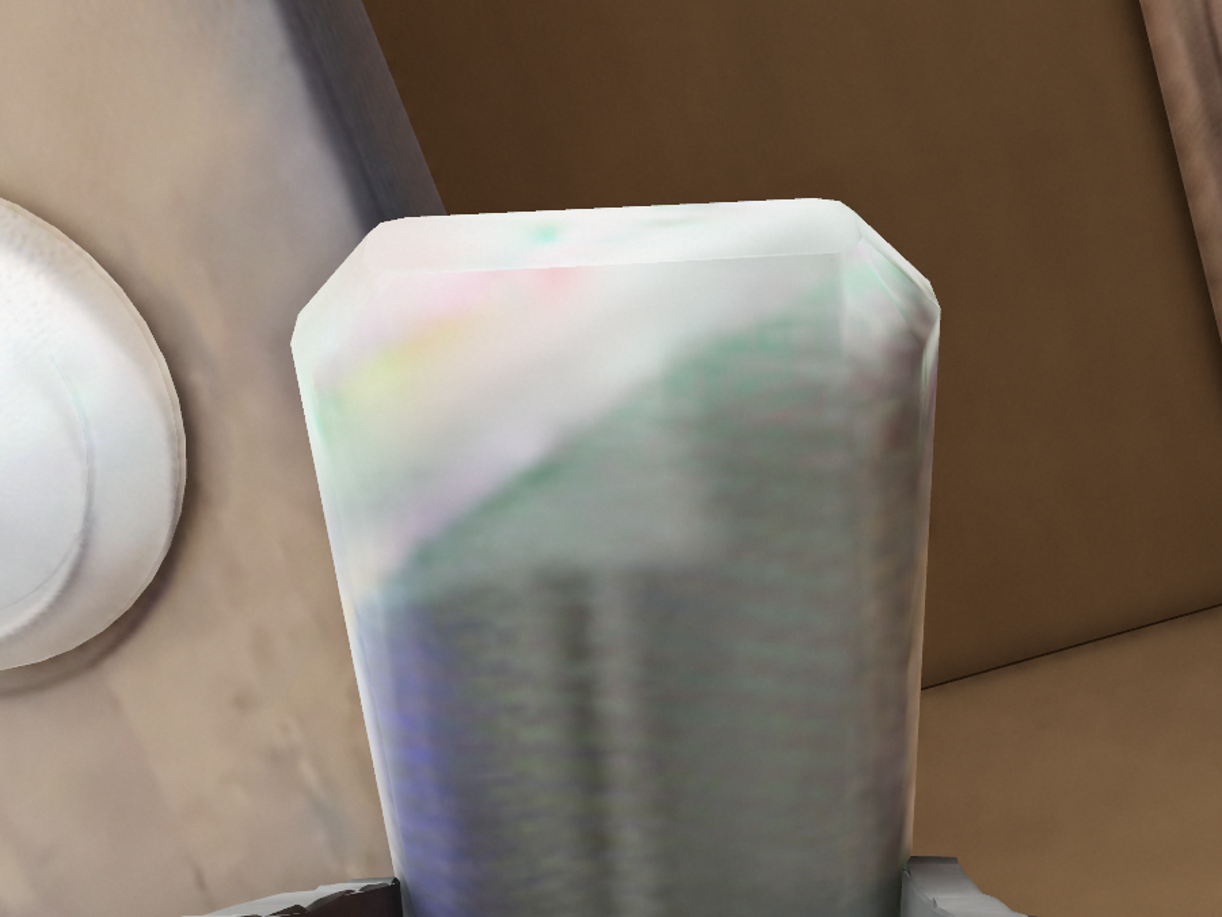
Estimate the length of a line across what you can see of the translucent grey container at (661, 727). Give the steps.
Real size ~ 2.1 cm
Edges: (366, 727), (917, 727)
Apparent size = 917 - 366 = 551 px
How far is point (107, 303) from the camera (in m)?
0.098
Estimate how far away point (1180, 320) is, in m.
0.241
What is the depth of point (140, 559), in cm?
10.3
